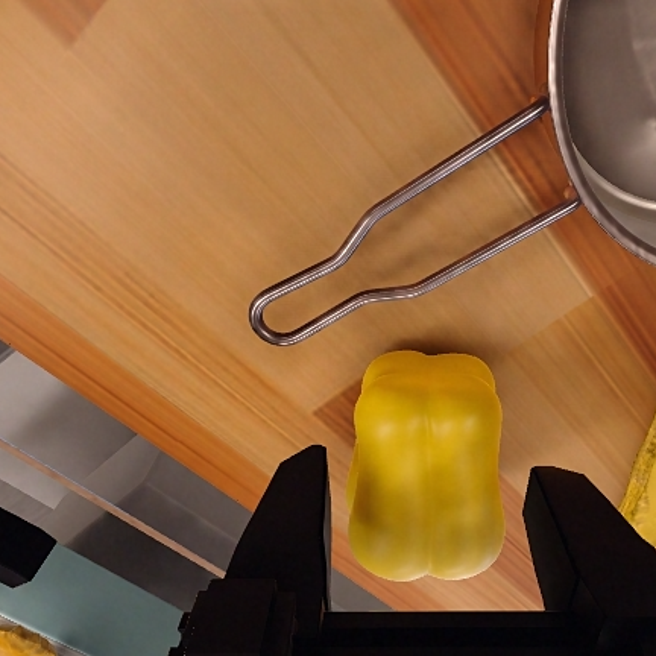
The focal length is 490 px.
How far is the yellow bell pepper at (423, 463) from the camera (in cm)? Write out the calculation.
Actual span: about 5.8 cm
Endpoints: (420, 352), (427, 573)
Span in pixels = sqrt((427 - 420)^2 + (573 - 352)^2) = 221 px
Depth = focal length * actual span / span in pixels = 490 * 5.8 / 221 = 12.9 cm
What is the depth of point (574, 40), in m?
0.108
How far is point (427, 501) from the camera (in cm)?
12.4
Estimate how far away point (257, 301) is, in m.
0.101
